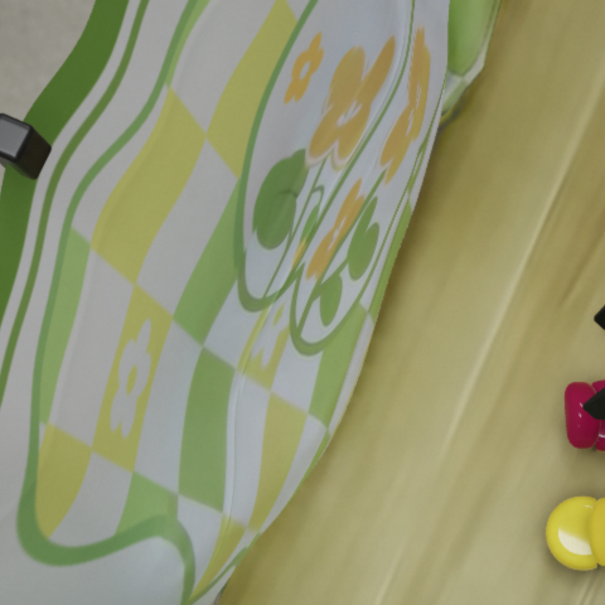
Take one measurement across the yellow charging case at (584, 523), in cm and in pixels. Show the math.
Actual size ≈ 4.9 cm
Endpoints: (584, 496), (584, 569)
Size in the image = 569 - 496 = 73 px
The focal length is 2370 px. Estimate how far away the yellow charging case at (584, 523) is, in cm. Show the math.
Depth = focal length × actual size / size in the image = 2370 × 4.9 / 73 = 159.1 cm
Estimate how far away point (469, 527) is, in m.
1.620
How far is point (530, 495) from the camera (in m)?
1.620
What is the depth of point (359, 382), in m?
1.648
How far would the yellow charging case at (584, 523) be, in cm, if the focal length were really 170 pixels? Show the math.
Depth = focal length × actual size / size in the image = 170 × 4.9 / 73 = 11.4 cm
